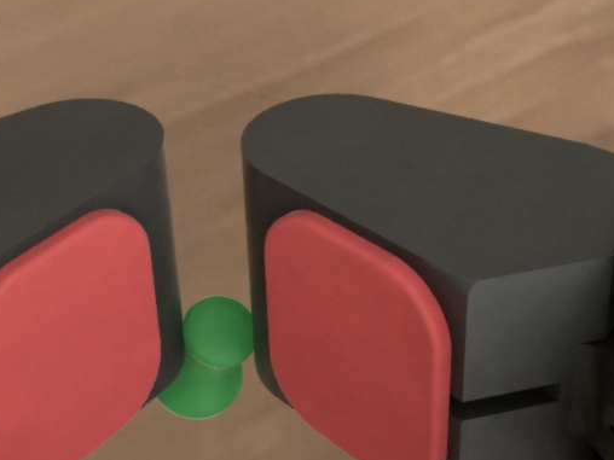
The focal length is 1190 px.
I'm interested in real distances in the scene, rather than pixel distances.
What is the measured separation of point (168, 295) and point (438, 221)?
4.5 cm

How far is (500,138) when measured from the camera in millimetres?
158

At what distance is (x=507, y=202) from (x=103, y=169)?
2.03 inches

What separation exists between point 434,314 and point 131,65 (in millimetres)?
238

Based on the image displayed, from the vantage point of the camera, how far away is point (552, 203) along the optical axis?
0.145m

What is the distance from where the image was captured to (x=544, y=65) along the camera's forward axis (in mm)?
410

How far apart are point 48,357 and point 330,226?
0.127 ft

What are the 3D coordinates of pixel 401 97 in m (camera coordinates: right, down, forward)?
(0.031, -0.043, 0.388)

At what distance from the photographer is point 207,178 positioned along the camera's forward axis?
35.8 cm

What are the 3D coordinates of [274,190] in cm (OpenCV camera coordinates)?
(-0.4, -0.5, 15.2)

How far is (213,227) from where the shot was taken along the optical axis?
35.5cm

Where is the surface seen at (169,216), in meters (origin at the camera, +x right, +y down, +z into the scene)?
(-0.019, -0.002, 0.166)

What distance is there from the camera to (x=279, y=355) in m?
0.163

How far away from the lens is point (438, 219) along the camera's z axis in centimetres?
14.3

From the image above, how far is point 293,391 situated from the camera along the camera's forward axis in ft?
0.540

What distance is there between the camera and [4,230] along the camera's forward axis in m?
0.143
